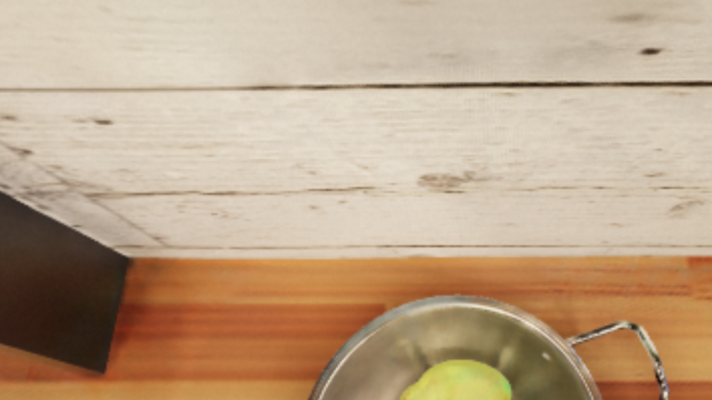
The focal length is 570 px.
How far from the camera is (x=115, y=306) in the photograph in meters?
0.24

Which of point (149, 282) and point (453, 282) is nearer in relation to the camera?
point (453, 282)

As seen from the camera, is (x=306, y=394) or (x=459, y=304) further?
(x=306, y=394)

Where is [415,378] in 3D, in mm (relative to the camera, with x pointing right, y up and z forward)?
(22, -65, 205)

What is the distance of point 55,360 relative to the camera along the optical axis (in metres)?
0.21

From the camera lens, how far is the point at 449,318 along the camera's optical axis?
0.19 metres

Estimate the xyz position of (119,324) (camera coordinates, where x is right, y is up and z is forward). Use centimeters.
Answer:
(-8.7, -4.8, 23.7)

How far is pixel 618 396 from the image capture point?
19.0 cm

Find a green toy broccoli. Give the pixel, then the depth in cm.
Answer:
(471, 390), 17.7 cm

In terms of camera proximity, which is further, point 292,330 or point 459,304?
point 292,330

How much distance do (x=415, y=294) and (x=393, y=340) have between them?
0.03 meters

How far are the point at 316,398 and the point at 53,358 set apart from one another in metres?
0.09

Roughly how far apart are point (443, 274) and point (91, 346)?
0.421ft

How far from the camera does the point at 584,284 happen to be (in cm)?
20.8

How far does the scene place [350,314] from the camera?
0.725 feet

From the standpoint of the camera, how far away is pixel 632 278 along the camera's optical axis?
8.06 inches

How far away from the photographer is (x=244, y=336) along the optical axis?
0.741ft

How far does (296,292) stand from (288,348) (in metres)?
0.02
